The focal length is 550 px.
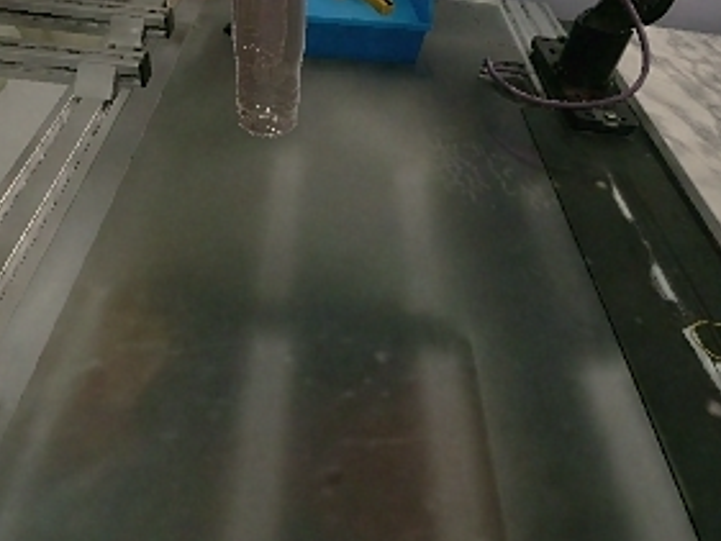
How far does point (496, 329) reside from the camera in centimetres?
39.9

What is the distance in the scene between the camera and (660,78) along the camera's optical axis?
746 millimetres

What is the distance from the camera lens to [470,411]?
34.8 centimetres

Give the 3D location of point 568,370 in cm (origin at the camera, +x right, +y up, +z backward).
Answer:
(13.8, -6.8, -38.3)

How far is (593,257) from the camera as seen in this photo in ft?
1.53

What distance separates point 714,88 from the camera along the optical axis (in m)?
0.75

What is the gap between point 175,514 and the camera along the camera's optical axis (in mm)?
276

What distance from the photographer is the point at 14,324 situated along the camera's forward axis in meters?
0.34

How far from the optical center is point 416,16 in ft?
2.15

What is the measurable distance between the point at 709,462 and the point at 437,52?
0.54 m

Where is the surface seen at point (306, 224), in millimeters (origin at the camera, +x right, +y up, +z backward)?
(-46, 37, -445)

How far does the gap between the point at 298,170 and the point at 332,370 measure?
0.693 feet

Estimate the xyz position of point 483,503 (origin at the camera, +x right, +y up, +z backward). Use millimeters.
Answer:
(66, -129, -308)

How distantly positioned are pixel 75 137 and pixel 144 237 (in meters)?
0.15

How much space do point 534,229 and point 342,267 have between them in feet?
0.59

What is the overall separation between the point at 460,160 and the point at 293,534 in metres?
0.38

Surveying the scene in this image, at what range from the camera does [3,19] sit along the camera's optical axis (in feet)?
1.98

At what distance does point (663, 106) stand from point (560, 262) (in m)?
0.36

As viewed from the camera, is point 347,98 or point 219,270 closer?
point 219,270
